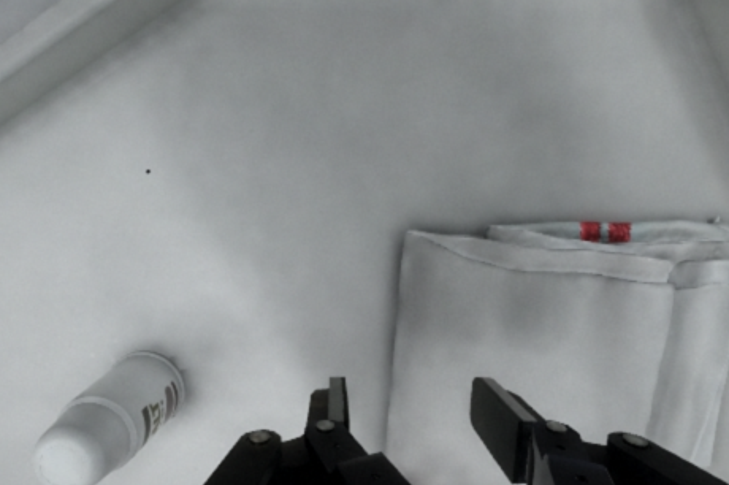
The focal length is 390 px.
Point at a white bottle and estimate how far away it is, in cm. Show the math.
Location: (103, 412)
Edge pixels: (79, 393), (137, 453)
Apparent span = sqrt((137 - 79)^2 + (453 - 393)^2) = 83 px
True span ≈ 3.7 cm
Depth = focal length * true span / apparent span = 390 * 3.7 / 83 = 17.4 cm
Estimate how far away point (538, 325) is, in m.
0.20
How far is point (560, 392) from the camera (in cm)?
20.9
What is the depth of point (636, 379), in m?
0.21
